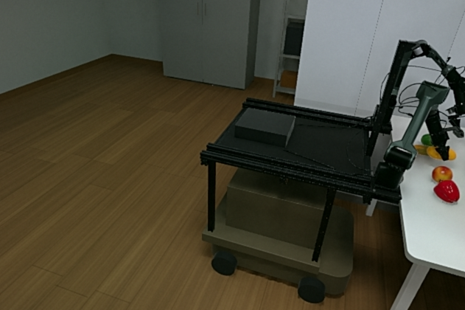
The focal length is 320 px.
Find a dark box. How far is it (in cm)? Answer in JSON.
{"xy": [279, 136], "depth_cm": 151.8}
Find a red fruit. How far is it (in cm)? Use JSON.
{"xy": [447, 175], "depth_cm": 135.4}
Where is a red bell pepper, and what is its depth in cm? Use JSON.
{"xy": [449, 187], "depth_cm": 127.0}
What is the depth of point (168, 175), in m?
2.597
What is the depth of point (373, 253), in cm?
202.0
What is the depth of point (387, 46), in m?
1.848
